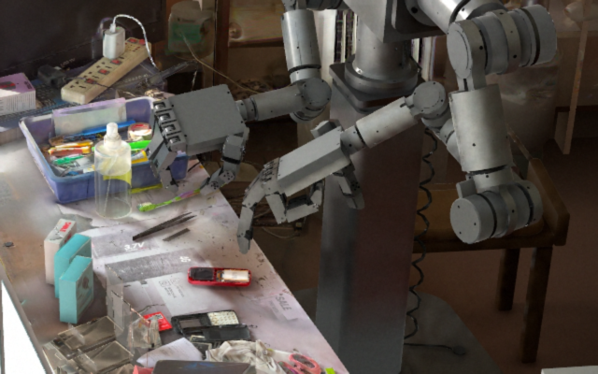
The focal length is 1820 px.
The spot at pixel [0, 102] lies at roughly 3.63 m from the camera.
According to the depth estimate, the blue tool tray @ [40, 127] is 3.61 m from the camera.
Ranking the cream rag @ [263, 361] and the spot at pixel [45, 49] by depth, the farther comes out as the spot at pixel [45, 49].
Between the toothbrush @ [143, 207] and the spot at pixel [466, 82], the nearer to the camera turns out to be the spot at pixel [466, 82].
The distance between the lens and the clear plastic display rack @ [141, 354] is 3.00 m.
